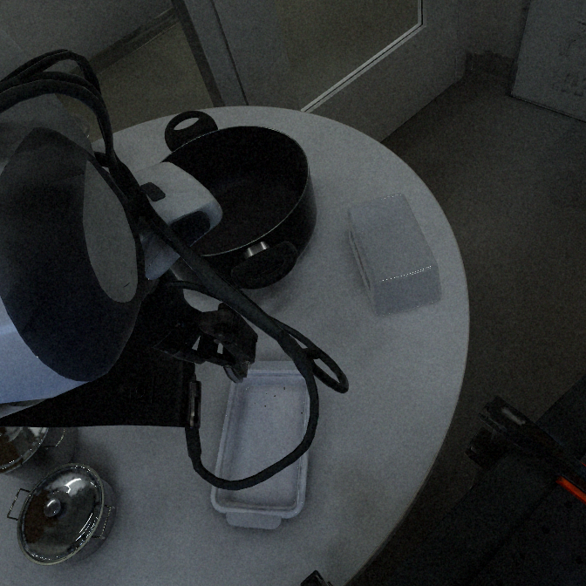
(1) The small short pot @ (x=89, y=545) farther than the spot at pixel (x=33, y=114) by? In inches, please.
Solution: 12.0
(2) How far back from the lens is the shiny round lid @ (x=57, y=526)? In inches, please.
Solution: 20.0
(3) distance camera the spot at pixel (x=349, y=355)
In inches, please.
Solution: 23.4
